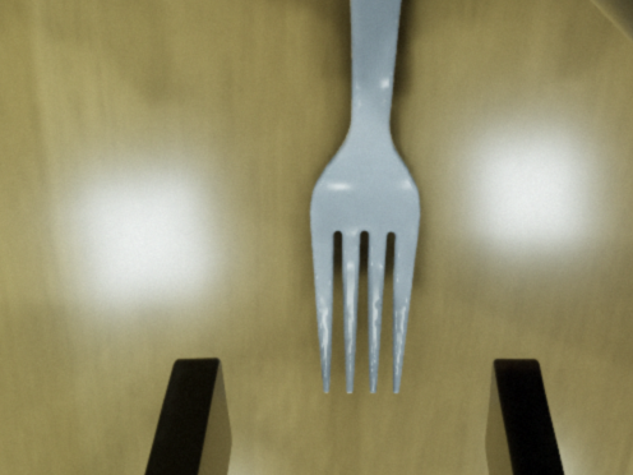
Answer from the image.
Estimate how far from the lens the plastic fork at pixel (370,192) is.
0.200 meters
Next: the spot at pixel (588,174) or the spot at pixel (546,456), which is closer to the camera?
the spot at pixel (546,456)
what's the real distance the plastic fork at pixel (370,192) to the spot at pixel (424,253)
0.022 meters
Please tell me the depth of the spot at pixel (469,316) as seen from the camera.
0.219 meters
Looking at this photo, what's the depth of the spot at pixel (489,79)?
0.188 meters
More than 0.1 meters between the camera and the spot at pixel (107,201)? (Y/N)
Y
What's the camera depth reading for the spot at pixel (165,355)?
0.228 meters
